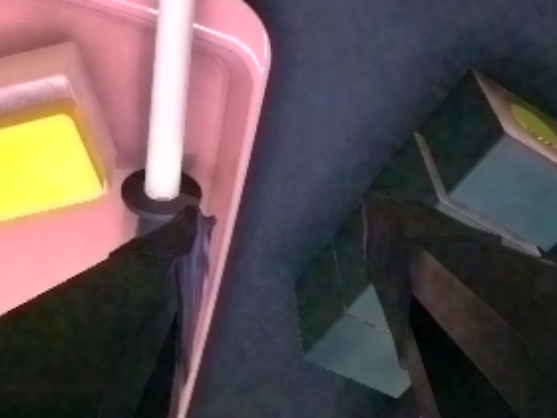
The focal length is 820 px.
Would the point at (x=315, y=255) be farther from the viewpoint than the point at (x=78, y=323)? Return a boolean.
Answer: True
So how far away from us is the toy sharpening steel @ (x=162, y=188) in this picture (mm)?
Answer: 229 mm
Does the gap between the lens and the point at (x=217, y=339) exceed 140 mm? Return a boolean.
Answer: True
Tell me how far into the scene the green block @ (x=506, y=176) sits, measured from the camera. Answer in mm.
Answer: 213 mm
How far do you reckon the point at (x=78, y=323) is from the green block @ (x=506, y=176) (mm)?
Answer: 146 mm
